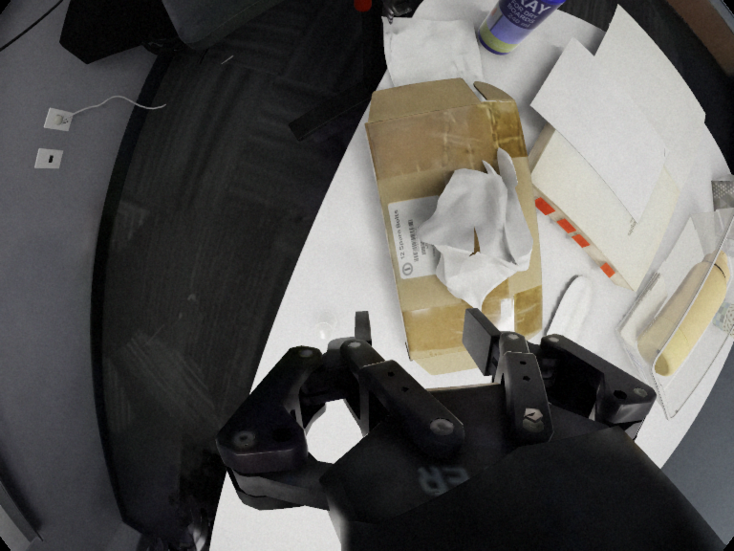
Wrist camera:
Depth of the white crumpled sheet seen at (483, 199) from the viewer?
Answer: about 9.8 inches
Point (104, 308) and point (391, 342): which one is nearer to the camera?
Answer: point (391, 342)
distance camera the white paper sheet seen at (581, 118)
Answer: about 10.7 inches
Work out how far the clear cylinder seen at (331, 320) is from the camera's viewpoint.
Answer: about 13.6 inches
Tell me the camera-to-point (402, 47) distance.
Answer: about 11.5 inches
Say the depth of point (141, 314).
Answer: about 44.6 inches
